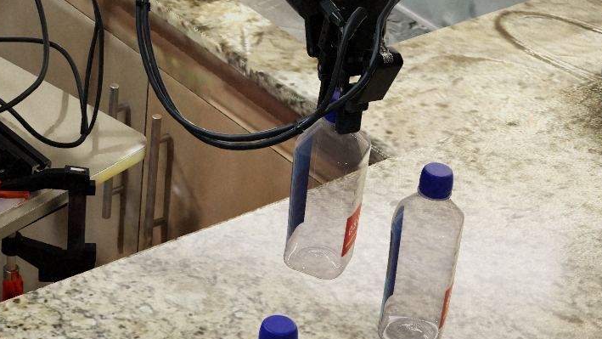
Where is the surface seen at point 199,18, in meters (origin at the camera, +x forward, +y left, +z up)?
(2.280, 0.122, 0.181)

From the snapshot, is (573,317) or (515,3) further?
(515,3)

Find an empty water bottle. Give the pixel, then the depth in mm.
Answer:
(418, 268), 1713 mm

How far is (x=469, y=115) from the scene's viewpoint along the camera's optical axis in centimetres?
215.1

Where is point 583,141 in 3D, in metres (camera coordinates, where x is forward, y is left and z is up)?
(2.129, -0.317, 0.031)

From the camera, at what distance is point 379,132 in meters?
2.098

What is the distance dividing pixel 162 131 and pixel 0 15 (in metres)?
0.375

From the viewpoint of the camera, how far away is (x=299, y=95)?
2.147 m

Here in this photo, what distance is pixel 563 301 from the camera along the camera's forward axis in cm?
185.9

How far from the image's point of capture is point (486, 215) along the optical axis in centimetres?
197.6

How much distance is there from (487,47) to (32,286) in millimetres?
866

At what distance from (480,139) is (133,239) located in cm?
62.5

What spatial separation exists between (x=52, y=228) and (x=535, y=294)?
103.0 cm

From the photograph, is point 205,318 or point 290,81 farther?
point 290,81

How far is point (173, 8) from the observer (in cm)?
229.4

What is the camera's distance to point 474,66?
2251 mm

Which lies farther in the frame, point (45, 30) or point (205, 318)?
point (45, 30)

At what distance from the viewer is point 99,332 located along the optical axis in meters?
1.737
